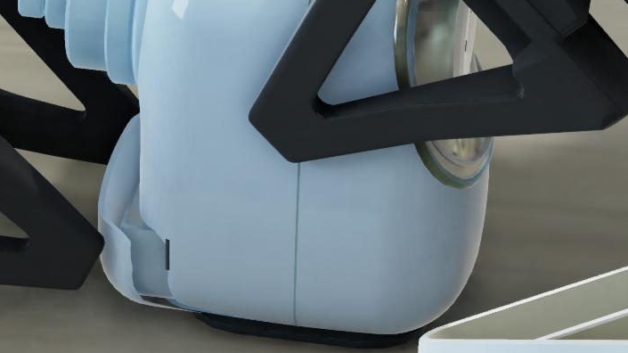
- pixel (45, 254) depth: 72.1 cm.
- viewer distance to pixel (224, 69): 69.2 cm.
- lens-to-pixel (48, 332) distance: 73.1 cm.
